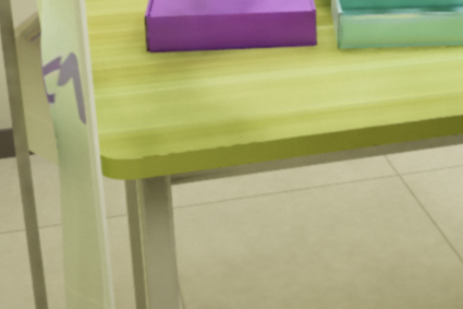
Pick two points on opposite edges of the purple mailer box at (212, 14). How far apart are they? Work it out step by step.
Actual size ~ 22.2 cm
Endpoints: (144, 17), (315, 10)
Size in pixels = sqrt((315 - 144)**2 + (17 - 10)**2) = 171 px
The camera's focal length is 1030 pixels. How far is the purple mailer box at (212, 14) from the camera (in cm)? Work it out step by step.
Distance from the camera = focal length * actual size / size in pixels = 1030 * 22.2 / 171 = 133.7 cm
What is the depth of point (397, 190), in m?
2.50
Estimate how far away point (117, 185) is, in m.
2.55
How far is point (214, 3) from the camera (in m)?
1.38
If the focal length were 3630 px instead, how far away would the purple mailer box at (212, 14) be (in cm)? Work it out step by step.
Distance from the camera = focal length * actual size / size in pixels = 3630 * 22.2 / 171 = 471.3 cm
